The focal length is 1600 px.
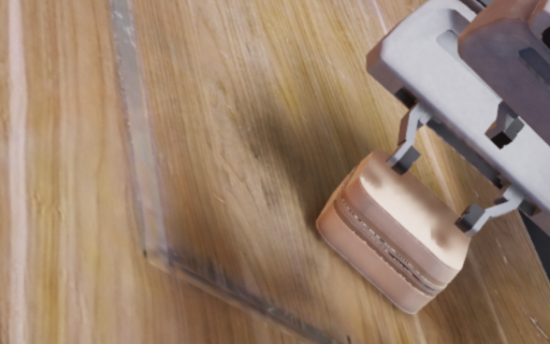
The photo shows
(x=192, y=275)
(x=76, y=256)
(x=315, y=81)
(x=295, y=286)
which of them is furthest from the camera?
(x=315, y=81)

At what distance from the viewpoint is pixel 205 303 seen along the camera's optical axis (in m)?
0.959

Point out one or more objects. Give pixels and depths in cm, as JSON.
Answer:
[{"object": "beige jewelry box", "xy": [391, 211], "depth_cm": 112.6}]

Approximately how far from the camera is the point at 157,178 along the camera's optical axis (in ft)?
3.393

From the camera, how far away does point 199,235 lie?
1016mm

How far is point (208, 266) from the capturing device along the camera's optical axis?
0.996 m

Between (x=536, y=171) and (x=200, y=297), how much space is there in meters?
0.302

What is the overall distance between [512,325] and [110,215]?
435 mm

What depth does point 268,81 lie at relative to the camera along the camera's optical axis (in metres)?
1.292

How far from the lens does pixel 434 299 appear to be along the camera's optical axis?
1201 mm

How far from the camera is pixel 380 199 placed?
1.129 metres

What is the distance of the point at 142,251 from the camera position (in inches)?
37.52

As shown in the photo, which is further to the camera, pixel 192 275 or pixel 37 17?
pixel 37 17

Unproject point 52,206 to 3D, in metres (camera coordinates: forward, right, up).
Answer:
(0.919, -0.128, -0.020)

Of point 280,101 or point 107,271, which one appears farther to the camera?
point 280,101

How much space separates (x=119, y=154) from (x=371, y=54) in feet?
0.719

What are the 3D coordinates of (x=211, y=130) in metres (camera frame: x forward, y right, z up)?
(1.146, -0.046, 0.030)

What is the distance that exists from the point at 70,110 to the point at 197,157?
11.3 centimetres
